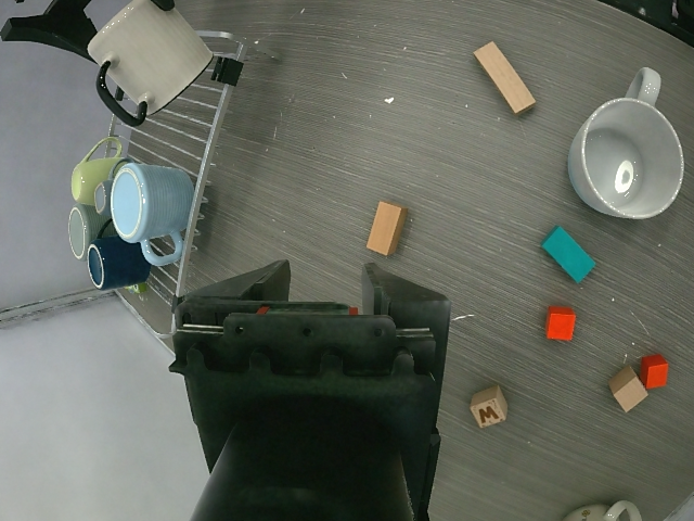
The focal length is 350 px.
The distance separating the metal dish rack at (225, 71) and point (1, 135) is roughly 0.468m.
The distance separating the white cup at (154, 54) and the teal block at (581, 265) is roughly 0.411m.
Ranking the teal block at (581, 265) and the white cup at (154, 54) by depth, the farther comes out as the teal block.
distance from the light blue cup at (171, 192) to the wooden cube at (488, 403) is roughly 0.436m
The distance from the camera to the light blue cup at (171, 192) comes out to 0.394m.
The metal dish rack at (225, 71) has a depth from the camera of 0.337m.
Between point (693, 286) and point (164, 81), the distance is 0.534m.
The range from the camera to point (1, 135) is 0.369m.
